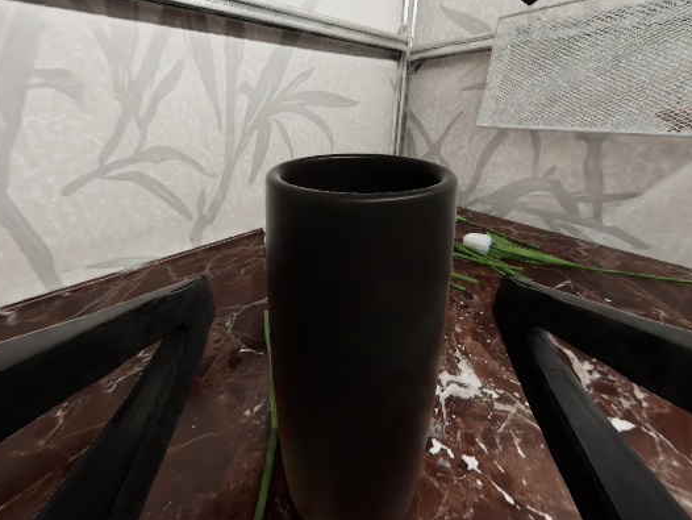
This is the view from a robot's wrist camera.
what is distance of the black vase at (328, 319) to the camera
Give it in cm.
It's 8.2 cm away.

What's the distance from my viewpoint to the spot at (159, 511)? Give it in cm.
I'd estimate 18.0 cm.

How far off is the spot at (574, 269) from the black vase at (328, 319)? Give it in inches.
About 19.8 in.

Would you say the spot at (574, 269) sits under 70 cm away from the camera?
yep

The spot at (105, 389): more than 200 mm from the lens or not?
yep

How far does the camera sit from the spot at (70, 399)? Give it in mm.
237 mm.

